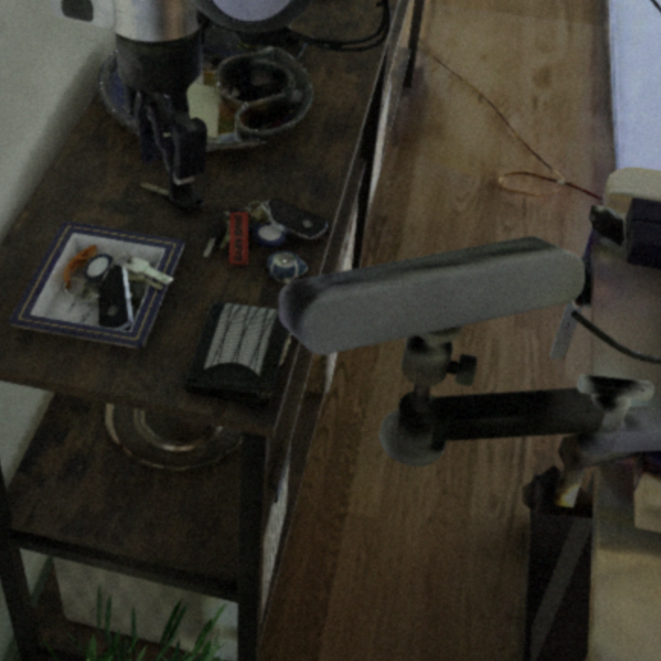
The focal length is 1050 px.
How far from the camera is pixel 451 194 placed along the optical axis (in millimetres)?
2471

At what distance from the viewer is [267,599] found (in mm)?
1595

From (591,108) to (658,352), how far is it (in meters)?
1.726

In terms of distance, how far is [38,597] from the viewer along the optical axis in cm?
156.3

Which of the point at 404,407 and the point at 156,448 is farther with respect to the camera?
the point at 156,448

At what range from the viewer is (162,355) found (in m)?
1.064

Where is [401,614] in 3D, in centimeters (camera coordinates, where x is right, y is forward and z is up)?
(10.9, 173.3, -44.9)

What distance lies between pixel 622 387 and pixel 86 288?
0.651 metres

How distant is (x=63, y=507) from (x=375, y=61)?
738mm

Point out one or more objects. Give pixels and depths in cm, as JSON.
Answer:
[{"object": "keys", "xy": [113, 314], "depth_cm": 106.6}, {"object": "square tray", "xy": [52, 300], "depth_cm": 109.7}]

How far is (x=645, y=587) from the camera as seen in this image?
38.64 inches

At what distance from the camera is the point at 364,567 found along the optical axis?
5.854 ft

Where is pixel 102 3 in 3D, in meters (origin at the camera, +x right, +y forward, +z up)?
(-0.187, 0.836, 0.269)

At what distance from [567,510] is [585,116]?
1.827 meters

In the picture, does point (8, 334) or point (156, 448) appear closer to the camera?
point (8, 334)

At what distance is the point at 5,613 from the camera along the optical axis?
1465 millimetres

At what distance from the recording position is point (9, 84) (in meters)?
1.122
